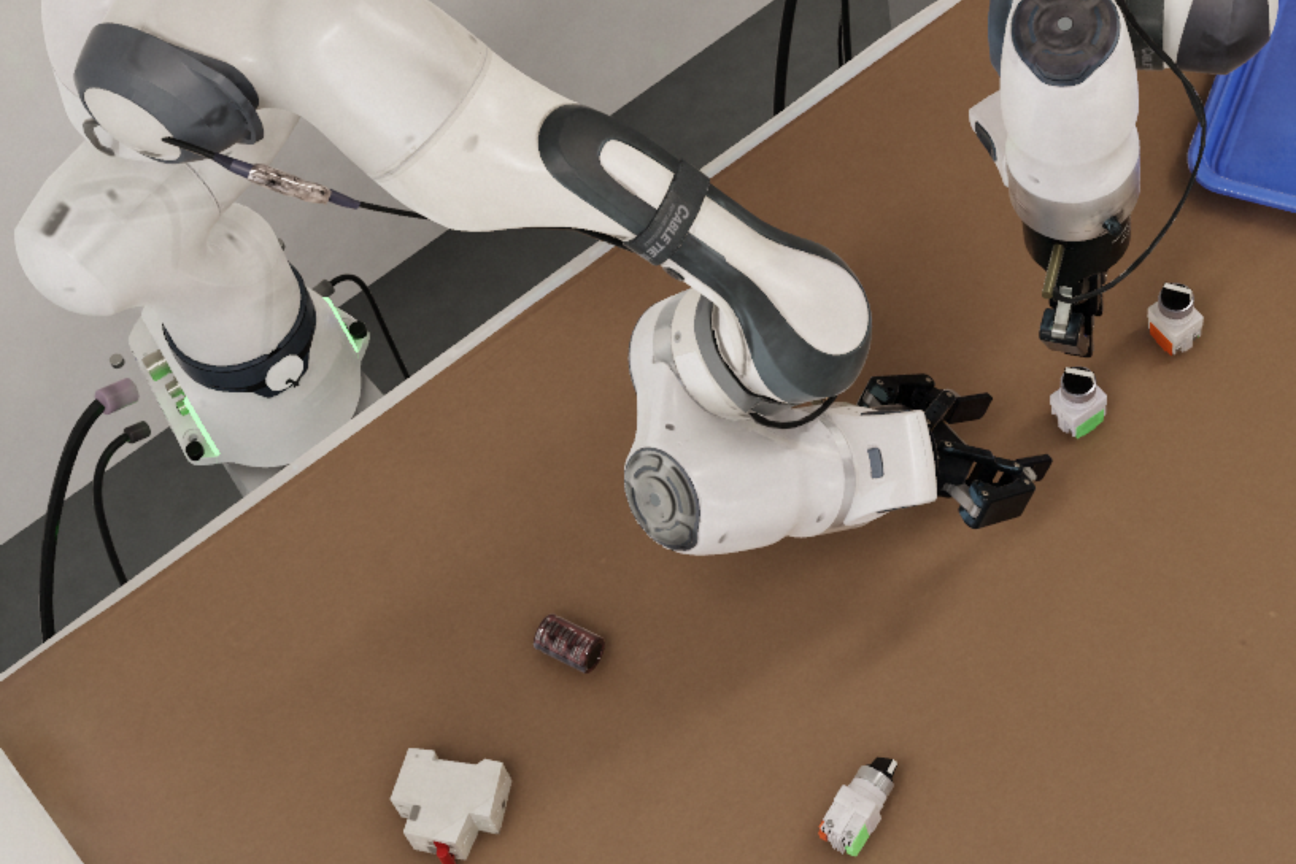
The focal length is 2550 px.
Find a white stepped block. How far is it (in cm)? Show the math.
Position in the image: (456, 820)
Endpoints: (390, 797), (501, 822)
Apparent size = √((501 - 390)² + (822 - 797)²) = 114 px
Physical size ≈ 8.2 cm
Distance from the camera = focal length · physical size / apparent size = 2550 · 8.2 / 114 = 183.4 cm
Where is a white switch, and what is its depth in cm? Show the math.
Position in the image: (856, 801)
Endpoints: (834, 848), (888, 757)
Apparent size = √((888 - 834)² + (848 - 757)²) = 106 px
Physical size ≈ 7.5 cm
Distance from the camera = focal length · physical size / apparent size = 2550 · 7.5 / 106 = 180.4 cm
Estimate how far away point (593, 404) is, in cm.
204.6
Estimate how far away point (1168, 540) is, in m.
1.935
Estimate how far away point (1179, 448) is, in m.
1.975
